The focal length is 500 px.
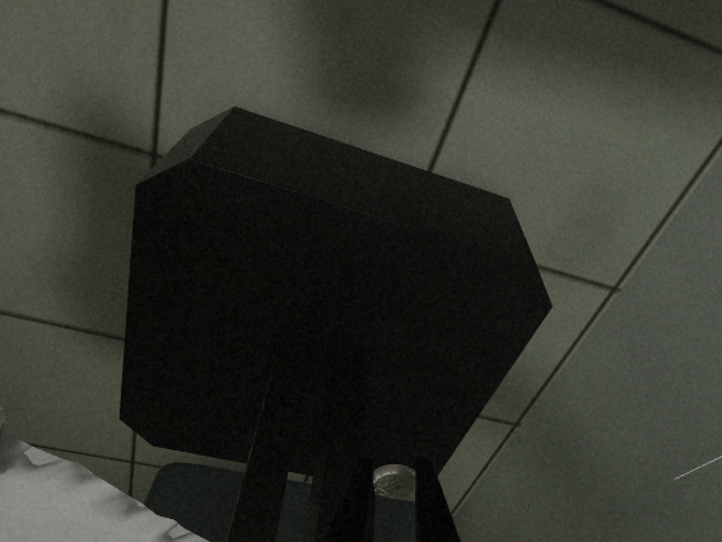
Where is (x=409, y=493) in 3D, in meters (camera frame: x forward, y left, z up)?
(0.115, -0.012, -0.051)

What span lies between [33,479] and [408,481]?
0.08m

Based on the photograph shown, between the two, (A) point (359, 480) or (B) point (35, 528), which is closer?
(A) point (359, 480)

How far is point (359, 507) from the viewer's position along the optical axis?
96 mm

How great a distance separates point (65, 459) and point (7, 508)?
0.02 metres

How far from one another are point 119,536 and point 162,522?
0.033 feet

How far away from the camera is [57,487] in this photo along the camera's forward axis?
0.12m

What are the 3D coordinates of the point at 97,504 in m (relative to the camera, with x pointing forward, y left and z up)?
(0.128, 0.062, -0.056)

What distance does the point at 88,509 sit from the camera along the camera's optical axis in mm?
127

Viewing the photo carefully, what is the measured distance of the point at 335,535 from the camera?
90 mm

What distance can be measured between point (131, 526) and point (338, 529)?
0.07 m

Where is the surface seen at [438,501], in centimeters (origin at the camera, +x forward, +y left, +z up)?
(9.6, -1.5, -4.4)

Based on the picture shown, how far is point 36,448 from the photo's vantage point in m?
0.12

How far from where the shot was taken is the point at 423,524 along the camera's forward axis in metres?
0.09

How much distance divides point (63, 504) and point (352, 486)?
72 millimetres

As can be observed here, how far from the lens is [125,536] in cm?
13.4

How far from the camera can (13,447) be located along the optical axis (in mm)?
118

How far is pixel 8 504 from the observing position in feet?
0.41

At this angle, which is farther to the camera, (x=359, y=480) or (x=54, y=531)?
(x=54, y=531)

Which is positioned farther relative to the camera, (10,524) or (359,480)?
(10,524)
